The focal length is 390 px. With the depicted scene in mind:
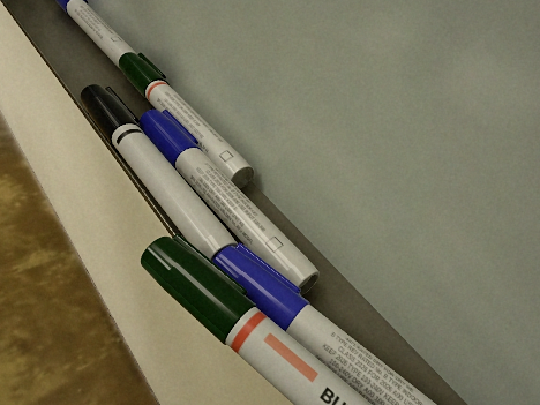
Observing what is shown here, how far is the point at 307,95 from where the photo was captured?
0.536ft

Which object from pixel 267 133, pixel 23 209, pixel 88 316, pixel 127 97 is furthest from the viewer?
pixel 23 209

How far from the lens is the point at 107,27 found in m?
0.298

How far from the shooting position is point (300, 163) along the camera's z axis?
0.182m

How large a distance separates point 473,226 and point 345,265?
70 millimetres

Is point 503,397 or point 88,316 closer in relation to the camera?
point 503,397

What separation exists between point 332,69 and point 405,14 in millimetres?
36

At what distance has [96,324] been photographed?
0.995m

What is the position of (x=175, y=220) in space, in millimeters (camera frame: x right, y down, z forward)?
(-42, 8, 180)

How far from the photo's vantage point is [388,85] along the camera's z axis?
0.130 metres

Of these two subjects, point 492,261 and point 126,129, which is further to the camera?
point 126,129

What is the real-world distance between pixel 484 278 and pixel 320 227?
8.0 cm

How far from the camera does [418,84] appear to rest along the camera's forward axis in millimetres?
120

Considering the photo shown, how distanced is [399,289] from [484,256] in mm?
43

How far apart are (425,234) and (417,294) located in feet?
0.092

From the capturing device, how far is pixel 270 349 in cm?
13.1

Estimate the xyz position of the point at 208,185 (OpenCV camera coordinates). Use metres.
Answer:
(-0.030, -0.008, 0.193)

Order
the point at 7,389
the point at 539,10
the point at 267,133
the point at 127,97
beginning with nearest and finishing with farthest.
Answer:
the point at 539,10 < the point at 267,133 < the point at 127,97 < the point at 7,389

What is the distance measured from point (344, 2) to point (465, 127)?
61 millimetres

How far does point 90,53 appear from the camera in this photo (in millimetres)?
299

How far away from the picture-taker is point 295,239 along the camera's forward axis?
19.6 cm

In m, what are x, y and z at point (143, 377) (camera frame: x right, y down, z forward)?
(-0.286, 0.402, 0.914)
